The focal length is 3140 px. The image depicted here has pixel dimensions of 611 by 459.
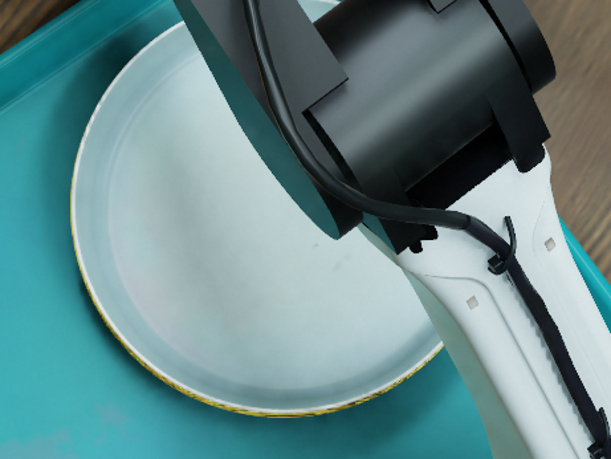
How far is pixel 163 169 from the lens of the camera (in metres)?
1.373

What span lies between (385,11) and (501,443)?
0.694 ft

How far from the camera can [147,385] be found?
1367mm

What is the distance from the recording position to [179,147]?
1.375m

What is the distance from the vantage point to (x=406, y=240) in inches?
40.53

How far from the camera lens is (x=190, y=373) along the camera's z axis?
1.352 meters

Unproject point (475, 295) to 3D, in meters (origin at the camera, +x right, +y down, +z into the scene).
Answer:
(0.057, 0.022, 1.065)

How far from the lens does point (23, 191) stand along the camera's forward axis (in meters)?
1.385

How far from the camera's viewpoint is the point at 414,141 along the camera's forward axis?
3.310 ft

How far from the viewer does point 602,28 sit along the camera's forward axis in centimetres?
140.6

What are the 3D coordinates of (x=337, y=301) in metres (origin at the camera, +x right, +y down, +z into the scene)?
(0.014, 0.031, 1.360)

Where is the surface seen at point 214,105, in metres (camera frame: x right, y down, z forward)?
(-0.040, -0.054, 1.378)

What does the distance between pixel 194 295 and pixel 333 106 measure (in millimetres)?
372

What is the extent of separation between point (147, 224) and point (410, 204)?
14.20 inches

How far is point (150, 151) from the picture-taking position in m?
1.375
